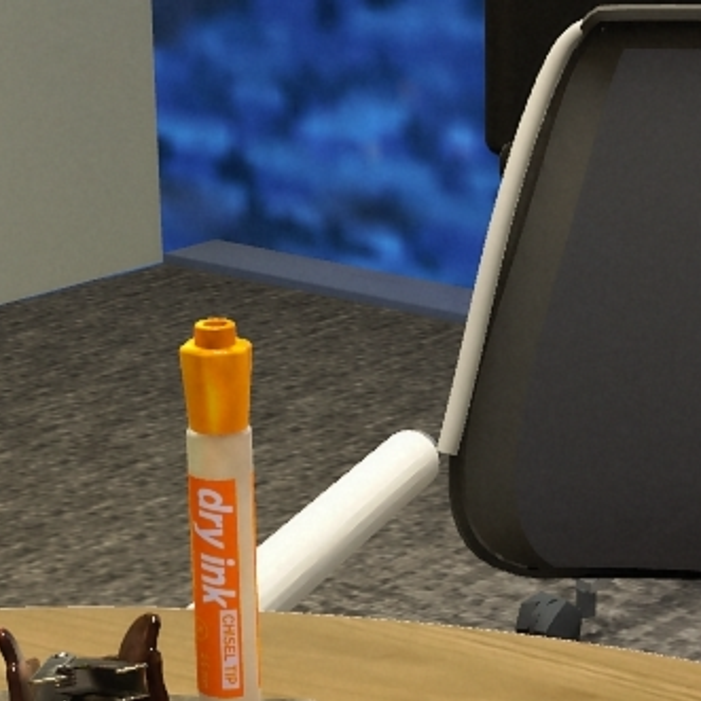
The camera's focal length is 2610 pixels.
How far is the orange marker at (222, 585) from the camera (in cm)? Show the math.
Physical size ≈ 1.7 cm
Opposite edges: (192, 586), (255, 584)
Apparent size = sqrt((255 - 192)^2 + (586 - 584)^2) = 63 px
Depth = focal length * physical size / apparent size = 2610 * 1.7 / 63 = 70.4 cm
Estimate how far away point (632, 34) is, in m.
1.203
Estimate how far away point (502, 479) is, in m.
1.199
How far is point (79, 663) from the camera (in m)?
0.742
